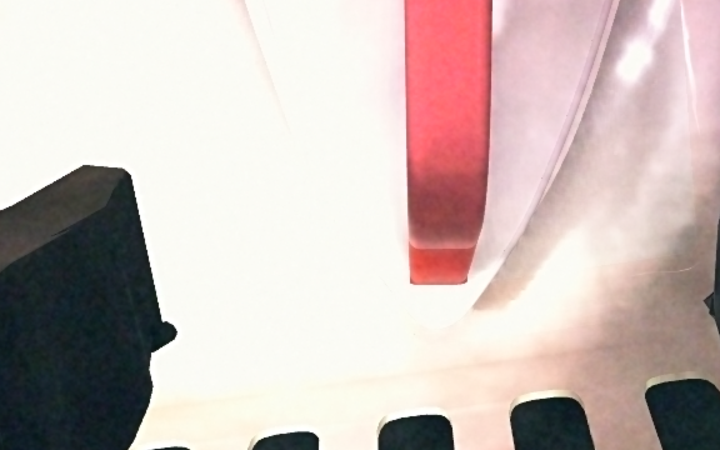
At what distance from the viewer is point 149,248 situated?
0.212m

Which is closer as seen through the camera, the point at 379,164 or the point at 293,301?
the point at 379,164

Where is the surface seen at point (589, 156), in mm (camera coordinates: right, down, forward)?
(44, -13, 202)

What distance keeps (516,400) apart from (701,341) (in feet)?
0.126

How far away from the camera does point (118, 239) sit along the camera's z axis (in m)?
0.083

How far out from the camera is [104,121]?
20.2cm

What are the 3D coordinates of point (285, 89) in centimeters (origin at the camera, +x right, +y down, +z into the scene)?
(-1.3, -2.3, 17.9)

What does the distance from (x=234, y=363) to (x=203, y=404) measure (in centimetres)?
1.1

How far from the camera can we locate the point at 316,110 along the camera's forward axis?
0.173m

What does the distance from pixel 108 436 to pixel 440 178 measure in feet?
0.195

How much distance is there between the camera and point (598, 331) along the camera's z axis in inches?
8.28

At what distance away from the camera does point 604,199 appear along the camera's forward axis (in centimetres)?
20.5

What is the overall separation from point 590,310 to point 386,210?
57 millimetres

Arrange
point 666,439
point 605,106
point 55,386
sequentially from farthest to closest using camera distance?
point 666,439, point 605,106, point 55,386

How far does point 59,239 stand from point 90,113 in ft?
0.437

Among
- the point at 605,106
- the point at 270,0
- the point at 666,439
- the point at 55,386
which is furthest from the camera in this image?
the point at 666,439

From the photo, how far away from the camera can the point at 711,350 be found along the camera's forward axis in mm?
201

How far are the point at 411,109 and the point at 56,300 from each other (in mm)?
60

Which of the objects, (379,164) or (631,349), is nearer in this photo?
(379,164)

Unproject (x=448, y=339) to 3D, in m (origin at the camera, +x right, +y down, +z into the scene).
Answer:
(0.018, 0.023, 0.215)

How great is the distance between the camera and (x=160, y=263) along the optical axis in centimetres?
21.3

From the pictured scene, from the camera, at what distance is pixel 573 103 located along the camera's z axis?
171 millimetres

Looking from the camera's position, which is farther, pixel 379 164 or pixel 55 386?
pixel 379 164
